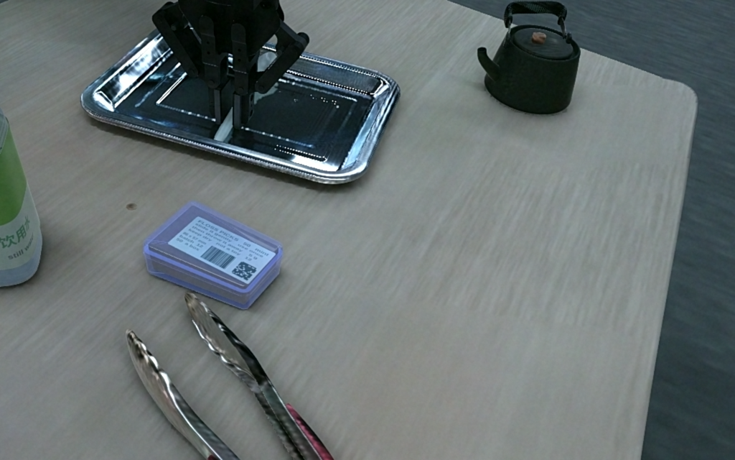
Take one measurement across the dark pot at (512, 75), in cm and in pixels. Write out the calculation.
Actual span ≈ 10.3 cm
Edge pixels: (478, 57), (579, 57)
Span in the image = 579 − 478 = 101 px
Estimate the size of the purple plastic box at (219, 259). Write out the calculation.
Actual span ≈ 8.5 cm
Edge pixels: (156, 229), (269, 284)
Span in the image = √((269 − 156)² + (284 − 229)²) = 126 px
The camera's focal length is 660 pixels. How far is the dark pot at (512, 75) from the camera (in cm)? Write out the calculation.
Distance from the camera = focal length × actual span ÷ span in the image = 660 × 10.3 ÷ 101 = 67.3 cm
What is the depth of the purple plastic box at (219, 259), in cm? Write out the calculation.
Distance from the camera = focal length × actual span ÷ span in the image = 660 × 8.5 ÷ 126 = 44.5 cm
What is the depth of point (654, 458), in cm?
124.5
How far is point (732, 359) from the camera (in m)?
1.453
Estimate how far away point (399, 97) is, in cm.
65.2
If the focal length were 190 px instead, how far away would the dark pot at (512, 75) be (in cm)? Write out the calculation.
Distance from the camera = focal length × actual span ÷ span in the image = 190 × 10.3 ÷ 101 = 19.4 cm
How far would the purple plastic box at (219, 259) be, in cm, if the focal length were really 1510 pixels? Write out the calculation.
Distance from the camera = focal length × actual span ÷ span in the image = 1510 × 8.5 ÷ 126 = 101.9 cm
